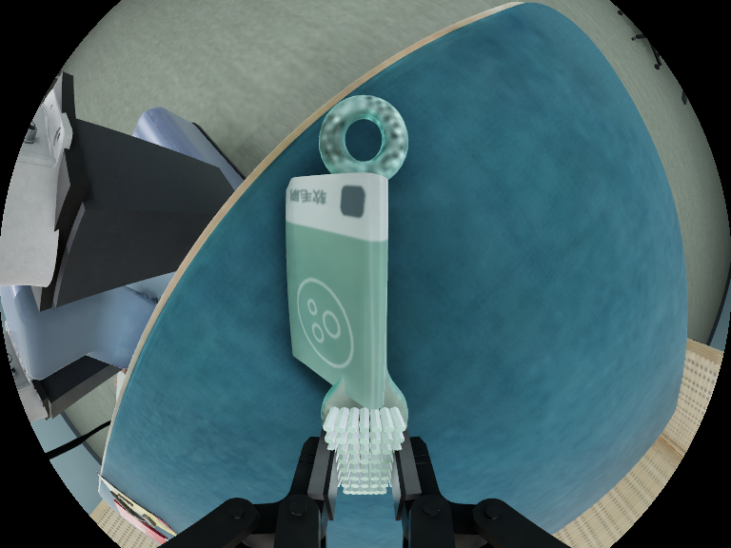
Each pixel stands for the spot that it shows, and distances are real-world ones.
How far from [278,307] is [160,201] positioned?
226 mm

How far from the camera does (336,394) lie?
8.5 cm

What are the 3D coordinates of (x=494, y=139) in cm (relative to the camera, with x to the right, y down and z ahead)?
(6.1, -6.4, 9.7)

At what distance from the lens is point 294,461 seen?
0.13m

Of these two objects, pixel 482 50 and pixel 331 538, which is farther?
pixel 331 538

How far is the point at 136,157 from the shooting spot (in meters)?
0.19

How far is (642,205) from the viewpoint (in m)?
0.10

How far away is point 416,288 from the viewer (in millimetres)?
109

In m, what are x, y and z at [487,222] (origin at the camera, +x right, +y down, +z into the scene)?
(0.055, -0.024, 0.104)

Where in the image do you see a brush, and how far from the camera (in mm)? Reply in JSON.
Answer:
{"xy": [364, 466], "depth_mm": 80}

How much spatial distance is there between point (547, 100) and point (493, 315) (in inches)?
4.94

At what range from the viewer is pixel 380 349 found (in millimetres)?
73

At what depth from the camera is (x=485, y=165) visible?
10.0cm

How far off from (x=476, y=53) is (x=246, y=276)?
0.16 m

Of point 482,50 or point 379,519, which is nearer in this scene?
point 482,50

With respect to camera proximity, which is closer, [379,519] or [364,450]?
[364,450]

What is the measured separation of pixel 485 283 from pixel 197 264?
0.14 meters

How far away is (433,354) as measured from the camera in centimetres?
11.5
